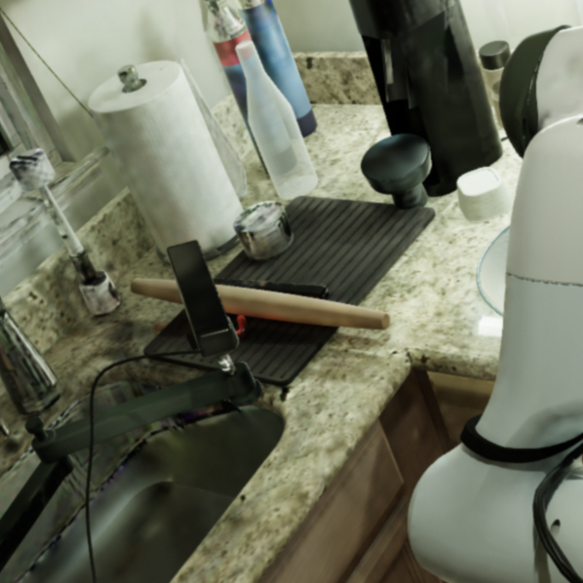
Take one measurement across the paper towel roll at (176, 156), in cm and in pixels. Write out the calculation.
True span ≈ 28.9 cm
Endpoints: (141, 87), (221, 245)
Apparent span = √((221 - 141)² + (245 - 87)²) = 177 px
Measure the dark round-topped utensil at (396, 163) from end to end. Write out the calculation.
True span ≈ 11.6 cm
Endpoints: (396, 134), (396, 207)
Apparent span = 207 - 134 = 73 px
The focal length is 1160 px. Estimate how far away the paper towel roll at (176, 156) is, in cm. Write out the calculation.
Distance = focal length × true span / apparent span = 1160 × 28.9 / 177 = 189.4 cm
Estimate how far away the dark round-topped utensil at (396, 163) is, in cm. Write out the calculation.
Distance = focal length × true span / apparent span = 1160 × 11.6 / 73 = 184.3 cm
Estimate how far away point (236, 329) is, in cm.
171.9
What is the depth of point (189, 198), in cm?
185.6
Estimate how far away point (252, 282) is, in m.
1.772
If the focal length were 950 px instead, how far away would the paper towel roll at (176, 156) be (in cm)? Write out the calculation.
Distance = focal length × true span / apparent span = 950 × 28.9 / 177 = 155.1 cm
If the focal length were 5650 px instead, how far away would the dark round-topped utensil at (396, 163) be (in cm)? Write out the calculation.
Distance = focal length × true span / apparent span = 5650 × 11.6 / 73 = 897.8 cm
